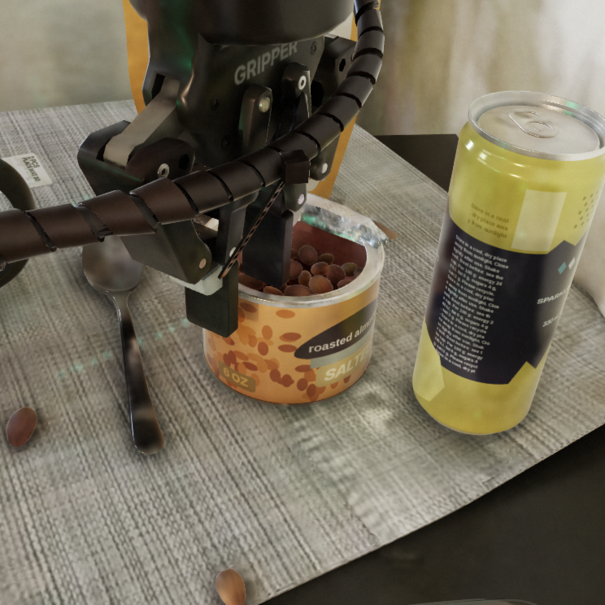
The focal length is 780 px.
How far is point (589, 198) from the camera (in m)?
0.282
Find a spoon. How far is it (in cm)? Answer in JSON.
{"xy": [100, 267], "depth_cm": 43.0}
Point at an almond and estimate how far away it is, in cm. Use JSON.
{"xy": [17, 433], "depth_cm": 33.0}
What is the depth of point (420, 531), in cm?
31.8
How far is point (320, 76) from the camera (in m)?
0.314
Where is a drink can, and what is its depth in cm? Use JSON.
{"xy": [506, 174], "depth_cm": 27.4}
